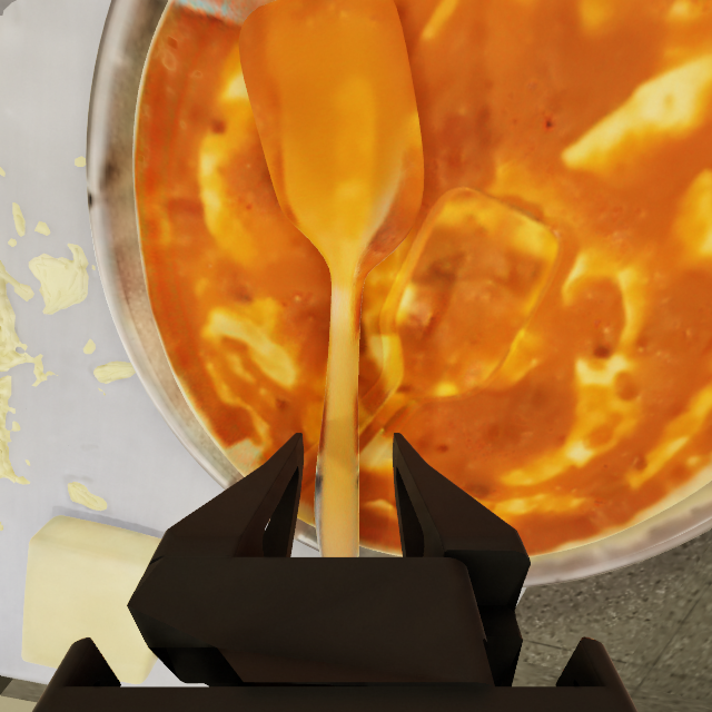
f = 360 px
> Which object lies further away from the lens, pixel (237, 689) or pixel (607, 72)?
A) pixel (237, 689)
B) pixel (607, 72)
B
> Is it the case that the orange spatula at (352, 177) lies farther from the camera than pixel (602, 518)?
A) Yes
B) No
B
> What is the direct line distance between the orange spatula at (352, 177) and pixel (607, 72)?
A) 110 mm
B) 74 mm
A
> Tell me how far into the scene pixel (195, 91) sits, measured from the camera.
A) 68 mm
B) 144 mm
B
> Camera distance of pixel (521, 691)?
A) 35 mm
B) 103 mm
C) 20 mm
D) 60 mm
D
